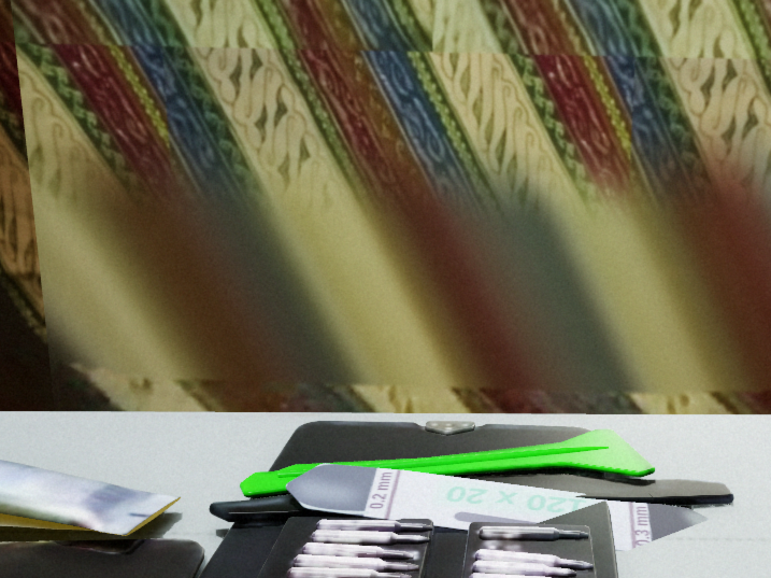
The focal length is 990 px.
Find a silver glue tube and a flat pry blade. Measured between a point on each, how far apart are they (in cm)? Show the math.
Silver glue tube: at (31, 487), depth ≈ 26.2 cm
Flat pry blade: at (324, 482), depth ≈ 27.5 cm
Gap across the image ≈ 7.5 cm
Depth gap = 27.5 - 26.2 = 1.3 cm
Total distance = √(gap across the image² + depth gap²) = √(7.5² + 1.3²) = 7.6 cm
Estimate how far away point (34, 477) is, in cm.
26.6
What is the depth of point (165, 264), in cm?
53.4
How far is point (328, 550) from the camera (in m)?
0.243
